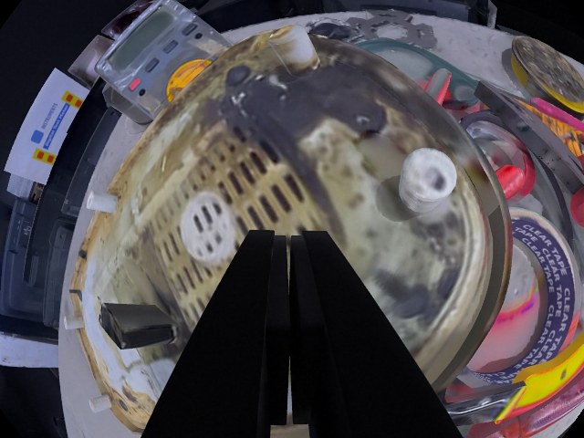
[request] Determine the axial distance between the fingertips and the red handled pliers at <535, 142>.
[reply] 1.0 inches
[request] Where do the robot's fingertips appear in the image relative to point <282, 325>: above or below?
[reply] Above
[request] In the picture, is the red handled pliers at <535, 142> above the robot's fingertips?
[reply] Yes
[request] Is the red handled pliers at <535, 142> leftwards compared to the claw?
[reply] No
